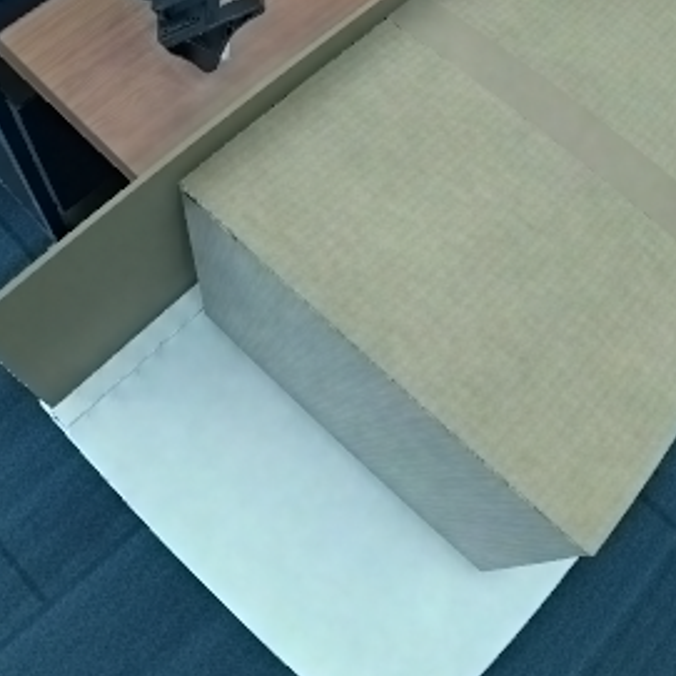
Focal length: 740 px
Where along the depth axis is the spot at (56, 223), counting from the camera?
[A] 1241 mm [B] 622 mm
[A] 1241 mm
At what distance from the camera does the cardboard box near (417, 300) appear?
[A] 1009 mm [B] 4490 mm [C] 2128 mm [D] 478 mm
[D] 478 mm
depth of the spot at (120, 597)
[A] 700 mm [B] 223 mm [C] 395 mm [D] 1239 mm
[D] 1239 mm
